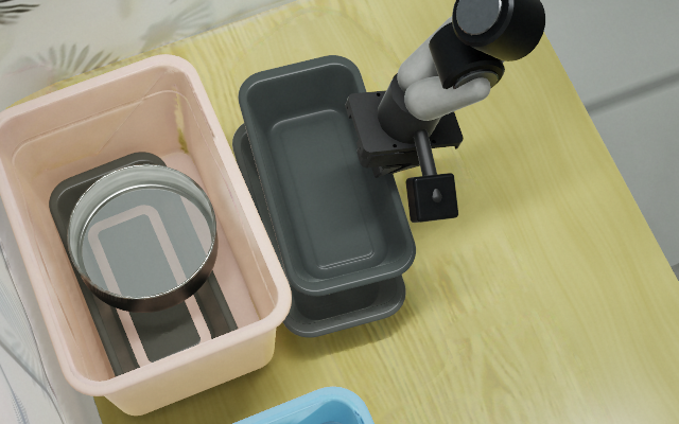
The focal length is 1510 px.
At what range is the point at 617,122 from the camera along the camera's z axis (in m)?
2.485

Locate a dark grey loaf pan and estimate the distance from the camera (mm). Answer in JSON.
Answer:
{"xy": [298, 156], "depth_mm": 1558}

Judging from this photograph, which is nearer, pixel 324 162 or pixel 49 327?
pixel 49 327

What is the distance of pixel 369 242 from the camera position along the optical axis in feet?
4.969

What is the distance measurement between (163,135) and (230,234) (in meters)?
0.138

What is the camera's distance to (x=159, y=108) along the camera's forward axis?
5.088 feet

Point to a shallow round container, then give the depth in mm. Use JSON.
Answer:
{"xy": [129, 225], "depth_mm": 1536}

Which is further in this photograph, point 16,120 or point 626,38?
point 626,38

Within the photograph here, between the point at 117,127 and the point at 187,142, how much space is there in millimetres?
89

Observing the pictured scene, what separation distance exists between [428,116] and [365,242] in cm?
19.4

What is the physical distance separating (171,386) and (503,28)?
1.547ft

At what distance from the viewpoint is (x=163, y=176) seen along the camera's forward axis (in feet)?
5.047

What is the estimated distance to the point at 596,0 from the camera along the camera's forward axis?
2590 mm

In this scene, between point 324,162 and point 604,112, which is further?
point 604,112

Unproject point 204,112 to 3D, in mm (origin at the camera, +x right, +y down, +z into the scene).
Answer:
(-131, -96, 1460)

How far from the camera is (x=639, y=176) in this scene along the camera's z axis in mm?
2440

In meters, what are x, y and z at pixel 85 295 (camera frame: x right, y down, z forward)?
(-0.254, 0.083, 1.508)

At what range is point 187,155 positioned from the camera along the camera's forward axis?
5.344 ft

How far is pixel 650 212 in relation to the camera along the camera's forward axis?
241.2 centimetres
